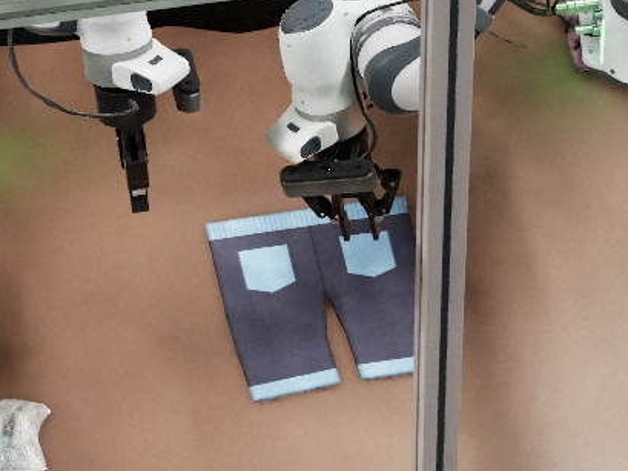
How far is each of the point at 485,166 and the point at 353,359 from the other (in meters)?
0.394

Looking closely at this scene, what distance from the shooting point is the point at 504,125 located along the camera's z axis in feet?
13.486

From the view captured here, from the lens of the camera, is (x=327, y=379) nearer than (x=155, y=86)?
No

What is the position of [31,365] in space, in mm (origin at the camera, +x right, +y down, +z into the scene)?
(-370, 171, 3825)

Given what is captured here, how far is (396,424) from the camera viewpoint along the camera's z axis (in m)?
3.753

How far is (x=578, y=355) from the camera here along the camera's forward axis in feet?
12.557

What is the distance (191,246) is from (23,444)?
417 millimetres

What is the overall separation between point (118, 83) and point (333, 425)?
1.763 feet

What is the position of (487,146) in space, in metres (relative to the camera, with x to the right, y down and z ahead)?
(0.243, -0.125, 4.083)

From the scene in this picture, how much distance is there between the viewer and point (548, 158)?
4066mm

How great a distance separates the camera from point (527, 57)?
4201 mm

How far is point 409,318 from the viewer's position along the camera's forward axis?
12.685ft

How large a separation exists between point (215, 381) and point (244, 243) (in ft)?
0.786

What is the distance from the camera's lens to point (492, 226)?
13.063ft

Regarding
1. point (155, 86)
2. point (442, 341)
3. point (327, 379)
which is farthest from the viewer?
point (327, 379)

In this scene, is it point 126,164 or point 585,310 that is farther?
point 585,310

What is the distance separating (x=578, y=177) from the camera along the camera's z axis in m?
4.042

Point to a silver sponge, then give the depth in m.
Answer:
[22,422], 3.718 m
